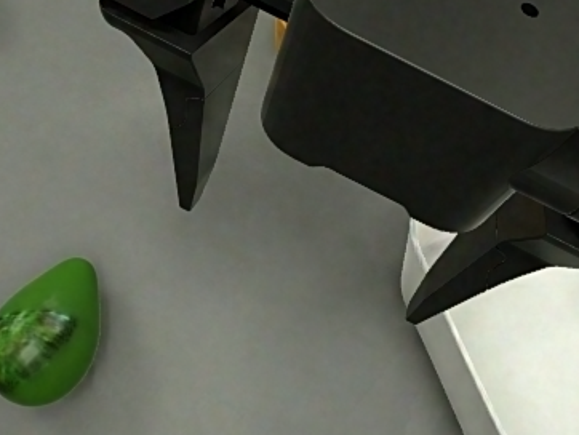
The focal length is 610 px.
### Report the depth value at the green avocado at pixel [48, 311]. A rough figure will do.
Approximately 0.32 metres.

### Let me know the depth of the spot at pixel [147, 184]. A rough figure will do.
I'd say 0.43 metres.

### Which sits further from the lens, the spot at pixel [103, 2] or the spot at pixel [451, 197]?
The spot at pixel [103, 2], I'd say.

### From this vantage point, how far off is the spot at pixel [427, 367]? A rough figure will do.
Estimated at 0.37 metres.

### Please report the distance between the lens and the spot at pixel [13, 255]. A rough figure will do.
Depth: 0.40 metres.

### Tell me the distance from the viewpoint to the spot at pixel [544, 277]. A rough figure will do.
The spot at pixel [544, 277] sits about 0.41 metres away.

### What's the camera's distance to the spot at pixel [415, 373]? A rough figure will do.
That's 0.37 metres.

